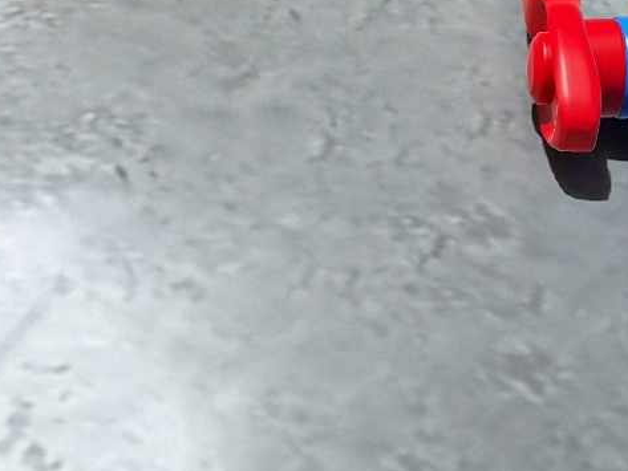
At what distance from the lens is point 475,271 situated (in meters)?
0.265

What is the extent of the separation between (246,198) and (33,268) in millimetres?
41

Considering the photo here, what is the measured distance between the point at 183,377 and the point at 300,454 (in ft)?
0.075

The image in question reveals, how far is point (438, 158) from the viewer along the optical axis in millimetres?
283

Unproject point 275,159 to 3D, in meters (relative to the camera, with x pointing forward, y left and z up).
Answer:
(0.276, 0.007, 0.014)

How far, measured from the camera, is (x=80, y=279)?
251 mm

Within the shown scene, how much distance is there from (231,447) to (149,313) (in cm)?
2.9

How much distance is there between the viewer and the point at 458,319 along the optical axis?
0.257m

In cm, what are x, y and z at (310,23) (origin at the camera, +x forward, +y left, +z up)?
(30.5, 0.1, 4.4)

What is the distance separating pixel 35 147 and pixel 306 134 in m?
0.051

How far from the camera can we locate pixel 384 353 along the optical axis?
9.82 inches

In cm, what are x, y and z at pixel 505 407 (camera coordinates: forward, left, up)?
(24.5, -3.1, -2.8)

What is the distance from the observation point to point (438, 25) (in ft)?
1.016

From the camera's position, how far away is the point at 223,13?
0.303 meters

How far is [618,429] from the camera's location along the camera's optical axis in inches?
9.68

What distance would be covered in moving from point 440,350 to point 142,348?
5.0 cm

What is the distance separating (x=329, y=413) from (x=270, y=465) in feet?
0.047

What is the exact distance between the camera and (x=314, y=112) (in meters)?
0.287
